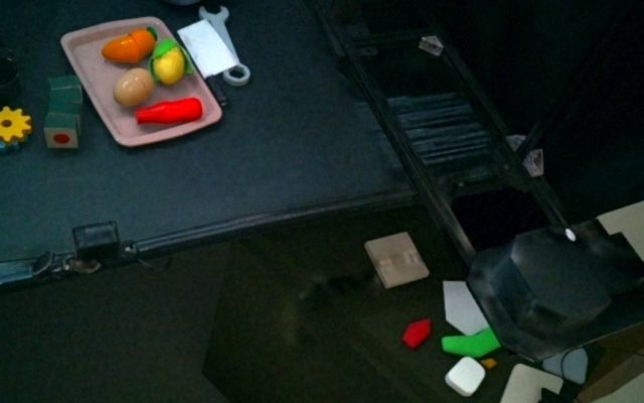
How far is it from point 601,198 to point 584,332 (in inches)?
8.50

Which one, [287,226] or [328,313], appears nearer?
[287,226]

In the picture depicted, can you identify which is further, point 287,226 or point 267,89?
point 267,89

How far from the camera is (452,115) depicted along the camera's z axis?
3.475ft

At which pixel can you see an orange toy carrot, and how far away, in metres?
(149, 37), 0.963 metres

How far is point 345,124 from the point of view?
3.269 ft

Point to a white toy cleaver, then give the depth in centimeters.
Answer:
[214, 59], 99.8 centimeters

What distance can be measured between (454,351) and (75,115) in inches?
23.39

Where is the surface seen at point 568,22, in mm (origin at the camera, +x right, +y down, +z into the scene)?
(324, -235, 924)

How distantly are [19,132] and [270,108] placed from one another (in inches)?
12.82

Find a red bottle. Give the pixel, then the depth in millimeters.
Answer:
[157,115], 896 millimeters

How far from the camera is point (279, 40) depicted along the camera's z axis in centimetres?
106.9

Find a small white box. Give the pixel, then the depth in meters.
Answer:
[471, 371], 0.973 meters

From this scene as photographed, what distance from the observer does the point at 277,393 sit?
1.286 meters

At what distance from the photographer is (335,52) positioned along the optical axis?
3.492 ft

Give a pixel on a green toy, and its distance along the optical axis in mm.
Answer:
[450,345], 989 mm

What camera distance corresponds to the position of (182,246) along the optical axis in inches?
32.86

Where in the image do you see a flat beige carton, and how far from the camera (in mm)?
(391,259), 1059 mm

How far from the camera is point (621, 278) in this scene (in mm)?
857

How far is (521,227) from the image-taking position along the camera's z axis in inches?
43.72

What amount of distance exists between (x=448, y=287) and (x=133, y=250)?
1.604ft

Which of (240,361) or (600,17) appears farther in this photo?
(240,361)

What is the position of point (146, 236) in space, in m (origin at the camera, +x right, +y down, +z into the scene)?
(-0.204, 0.040, 0.818)
